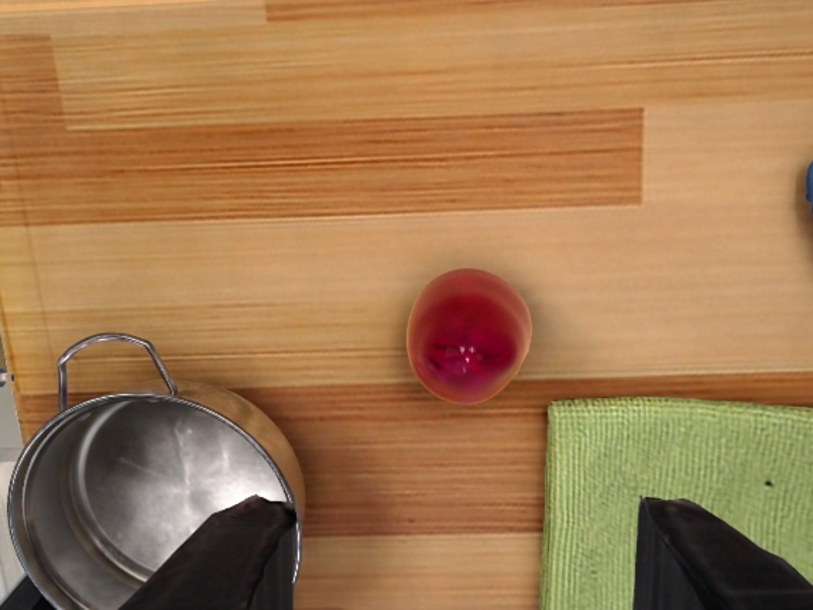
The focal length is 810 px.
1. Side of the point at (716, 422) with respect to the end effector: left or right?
right
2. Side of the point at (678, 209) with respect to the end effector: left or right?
right
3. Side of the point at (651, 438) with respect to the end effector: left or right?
right
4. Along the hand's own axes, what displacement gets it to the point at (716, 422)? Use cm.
right: 9.1, down: 2.9, forward: 14.9
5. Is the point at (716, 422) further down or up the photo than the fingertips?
Up.
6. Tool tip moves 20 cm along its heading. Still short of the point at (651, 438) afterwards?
No.
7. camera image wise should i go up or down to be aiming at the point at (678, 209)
up
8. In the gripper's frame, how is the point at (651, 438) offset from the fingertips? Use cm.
right: 6.9, down: 3.5, forward: 15.0
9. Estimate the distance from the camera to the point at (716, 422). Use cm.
27.5
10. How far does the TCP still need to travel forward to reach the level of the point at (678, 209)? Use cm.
15.2
